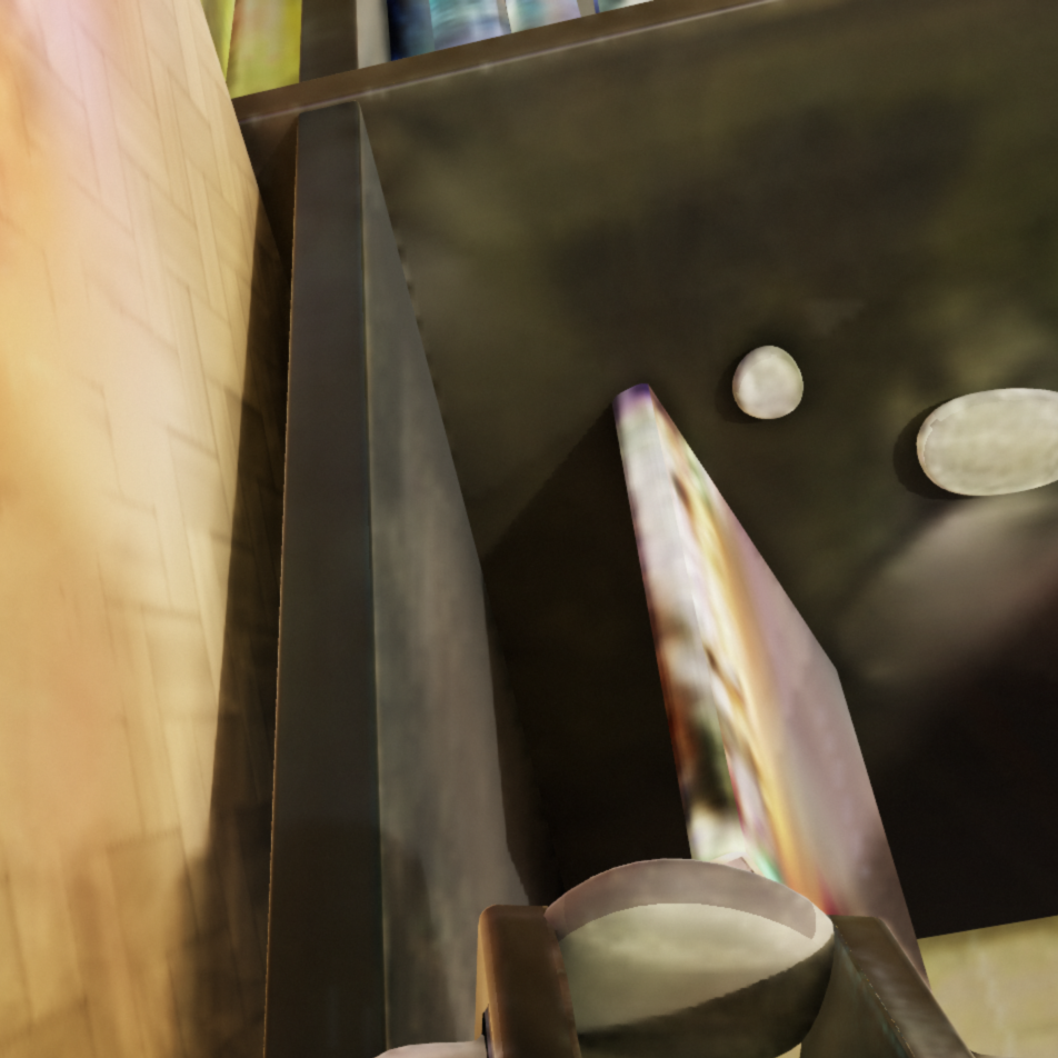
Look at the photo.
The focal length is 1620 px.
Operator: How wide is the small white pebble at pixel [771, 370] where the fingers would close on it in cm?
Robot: 2.0 centimetres
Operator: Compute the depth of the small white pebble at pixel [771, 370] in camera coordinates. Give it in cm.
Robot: 45.2 centimetres
